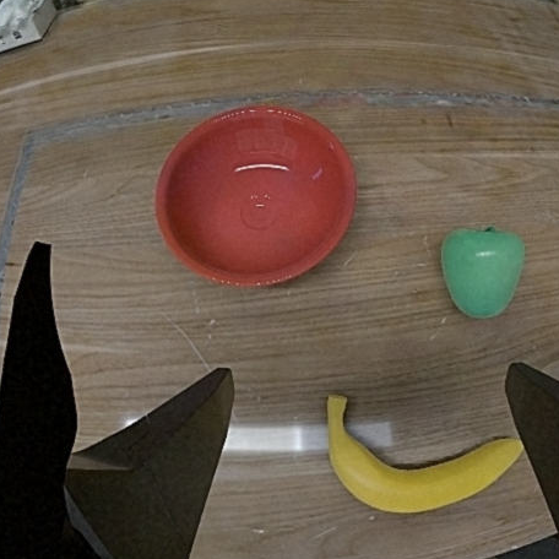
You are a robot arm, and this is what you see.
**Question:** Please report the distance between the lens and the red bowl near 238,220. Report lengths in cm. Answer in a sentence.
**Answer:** The estimated depth of the red bowl near 238,220 from the camera is 34.6 cm.

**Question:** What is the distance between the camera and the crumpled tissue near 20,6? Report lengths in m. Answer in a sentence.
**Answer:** The crumpled tissue near 20,6 is at a depth of 0.409 m.

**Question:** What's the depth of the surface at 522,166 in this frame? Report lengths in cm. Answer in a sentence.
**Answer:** From where the picture was taken, the surface at 522,166 is about 35.1 cm away.

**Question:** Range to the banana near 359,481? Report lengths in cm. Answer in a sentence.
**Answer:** The banana near 359,481 lies at roughly 25.7 cm from the camera.

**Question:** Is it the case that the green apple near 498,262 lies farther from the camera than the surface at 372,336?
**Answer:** no

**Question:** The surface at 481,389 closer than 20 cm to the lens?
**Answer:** no

